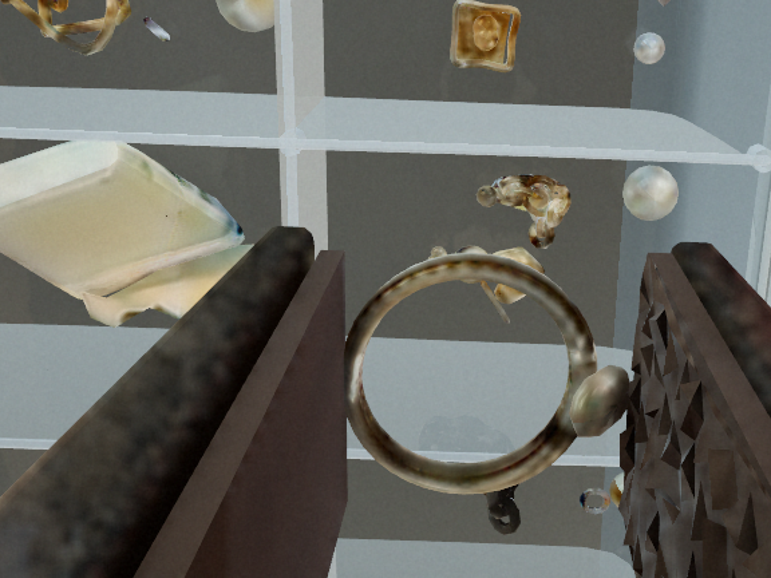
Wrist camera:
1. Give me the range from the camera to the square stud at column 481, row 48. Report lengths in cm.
It's roughly 15.7cm from the lens.
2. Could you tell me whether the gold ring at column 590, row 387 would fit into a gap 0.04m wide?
Yep
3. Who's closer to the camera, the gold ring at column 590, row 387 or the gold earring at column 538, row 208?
That would be the gold ring.
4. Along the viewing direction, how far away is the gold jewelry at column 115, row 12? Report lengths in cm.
Roughly 15.6cm from the viewpoint.
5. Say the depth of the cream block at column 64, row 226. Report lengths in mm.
Maybe 149mm.
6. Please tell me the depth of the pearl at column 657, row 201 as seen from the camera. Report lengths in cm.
The depth is 16.0cm.
